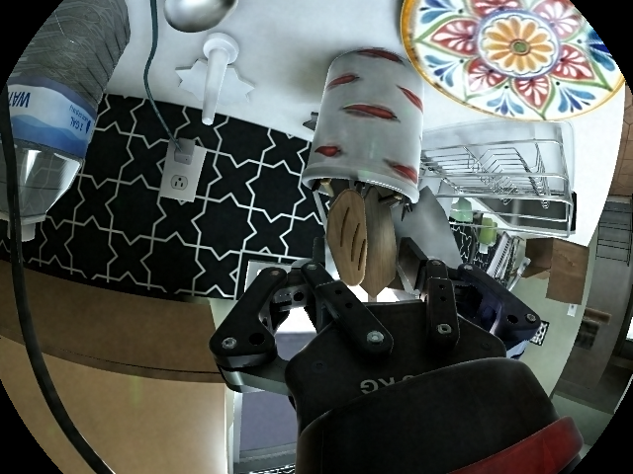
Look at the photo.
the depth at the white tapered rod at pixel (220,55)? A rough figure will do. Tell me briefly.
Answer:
23 centimetres, roughly.
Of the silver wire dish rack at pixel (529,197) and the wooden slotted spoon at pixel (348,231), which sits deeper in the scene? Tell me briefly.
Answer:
The silver wire dish rack is the more distant one.
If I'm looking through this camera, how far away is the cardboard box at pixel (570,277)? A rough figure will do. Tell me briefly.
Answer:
That's 77 centimetres.
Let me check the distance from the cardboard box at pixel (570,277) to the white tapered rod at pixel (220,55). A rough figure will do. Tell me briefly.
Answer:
I get 169 centimetres.
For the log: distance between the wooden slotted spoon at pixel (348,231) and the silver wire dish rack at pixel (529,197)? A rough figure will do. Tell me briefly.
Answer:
Estimated: 27 centimetres.
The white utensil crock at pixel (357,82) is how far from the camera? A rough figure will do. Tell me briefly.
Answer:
The depth is 22 centimetres.
